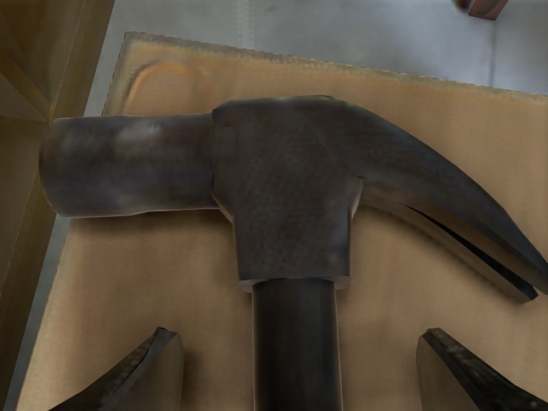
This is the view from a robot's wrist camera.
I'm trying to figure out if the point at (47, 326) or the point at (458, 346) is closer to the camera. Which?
the point at (458, 346)

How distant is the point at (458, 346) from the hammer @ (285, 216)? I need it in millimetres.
48 mm

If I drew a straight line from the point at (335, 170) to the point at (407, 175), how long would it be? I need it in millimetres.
17 mm

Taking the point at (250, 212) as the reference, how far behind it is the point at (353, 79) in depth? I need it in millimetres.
36 mm

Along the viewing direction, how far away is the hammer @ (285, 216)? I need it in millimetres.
147 mm

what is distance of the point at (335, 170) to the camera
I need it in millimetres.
149 mm

